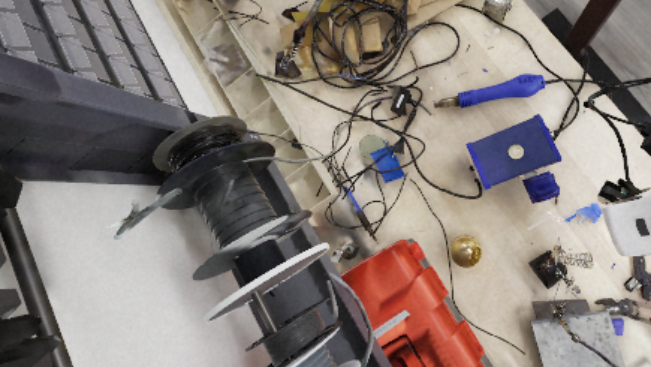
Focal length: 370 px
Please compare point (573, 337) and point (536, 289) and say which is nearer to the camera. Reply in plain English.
Depth-wise, of point (573, 337) and point (536, 289), the nearer is point (573, 337).
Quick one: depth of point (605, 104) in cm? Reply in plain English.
The distance between the lens and point (605, 104) is 72.4 cm.
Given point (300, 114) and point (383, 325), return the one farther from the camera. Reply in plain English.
As for point (300, 114) and point (383, 325), the farther away is point (300, 114).
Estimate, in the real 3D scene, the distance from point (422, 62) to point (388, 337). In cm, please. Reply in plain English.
The segment joining point (422, 62) and point (388, 337) has a length of 62.0 cm.
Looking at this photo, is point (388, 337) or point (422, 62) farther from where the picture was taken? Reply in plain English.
In terms of distance to the camera, between point (388, 337) and point (422, 62) the larger belongs to point (422, 62).
